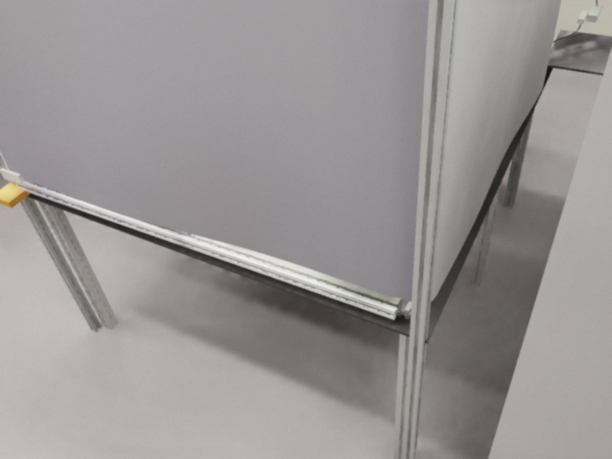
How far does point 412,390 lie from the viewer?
133.1 centimetres

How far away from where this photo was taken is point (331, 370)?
6.403 feet

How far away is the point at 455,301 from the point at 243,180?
3.972 ft

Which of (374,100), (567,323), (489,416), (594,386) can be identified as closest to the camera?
(374,100)

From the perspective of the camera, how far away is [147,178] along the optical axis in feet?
4.407

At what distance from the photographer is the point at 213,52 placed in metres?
1.007

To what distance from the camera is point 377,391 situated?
1880mm

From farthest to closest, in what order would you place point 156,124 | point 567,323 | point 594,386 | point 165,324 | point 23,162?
point 165,324, point 23,162, point 156,124, point 594,386, point 567,323

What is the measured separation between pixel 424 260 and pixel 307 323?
3.762 feet

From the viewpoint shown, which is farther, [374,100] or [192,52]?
[192,52]

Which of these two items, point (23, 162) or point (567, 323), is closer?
point (567, 323)

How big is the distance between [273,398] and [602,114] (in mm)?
1441

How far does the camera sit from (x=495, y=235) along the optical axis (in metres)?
2.357

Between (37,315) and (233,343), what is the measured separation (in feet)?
2.644

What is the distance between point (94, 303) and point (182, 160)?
1046mm

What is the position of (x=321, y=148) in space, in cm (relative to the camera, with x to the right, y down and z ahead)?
(2.8, -14.6, 103.2)

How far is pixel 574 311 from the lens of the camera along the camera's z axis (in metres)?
0.973

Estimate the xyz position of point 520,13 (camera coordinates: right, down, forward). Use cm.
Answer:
(39.4, -39.5, 105.0)

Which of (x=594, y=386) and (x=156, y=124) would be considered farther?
(x=156, y=124)

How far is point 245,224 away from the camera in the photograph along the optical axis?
129.4 cm

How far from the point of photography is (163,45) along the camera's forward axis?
3.460 ft

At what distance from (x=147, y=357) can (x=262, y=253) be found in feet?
3.111

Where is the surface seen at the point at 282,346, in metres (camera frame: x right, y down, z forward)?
(-0.084, 0.416, 2.042)
